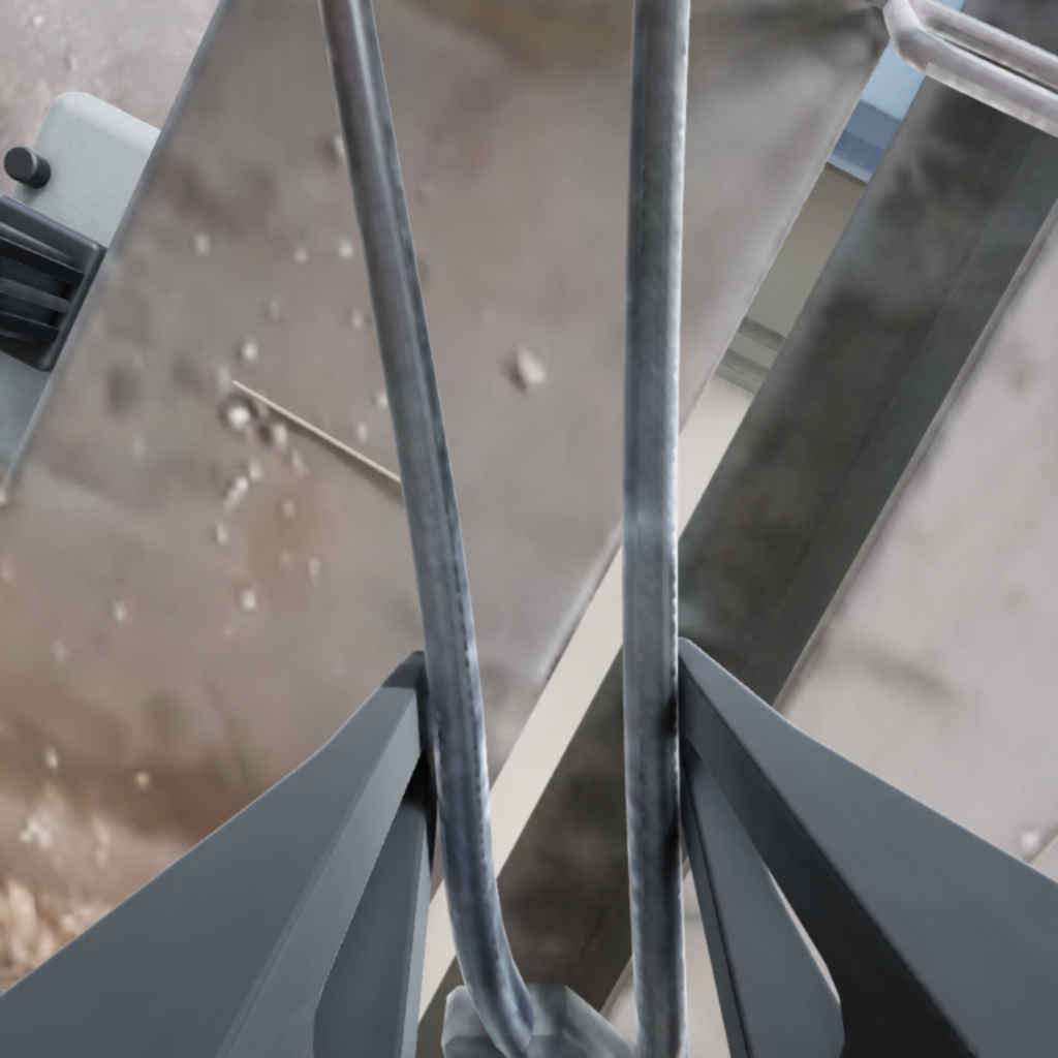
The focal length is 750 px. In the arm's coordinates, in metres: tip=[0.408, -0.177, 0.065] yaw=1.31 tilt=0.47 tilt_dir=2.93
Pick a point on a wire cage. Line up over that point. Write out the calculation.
Wire cage: at (987, 78)
Where the gripper would land: (549, 585)
Gap right in the picture ≈ 0.086 m
Gap up in the picture ≈ 0.101 m
Picture right, in the arm's axes = (cos(yaw), sin(yaw)) = (cos(1.31), sin(1.31)) = (0.258, 0.966)
Picture up, in the arm's axes = (-sin(yaw), cos(yaw)) = (-0.966, 0.258)
Move = gap right × picture right + gap up × picture up = 0.086 × (0.258, 0.966) + 0.101 × (-0.966, 0.258) = (-0.075, 0.109) m
Target = tip + move = (0.408, -0.177) + (-0.075, 0.109) = (0.333, -0.068) m
Length of the move = √((-0.075)² + 0.109²) = 0.132 m
Already lined up (within 0.02 m)? 0.132 ≥ 0.02, so no
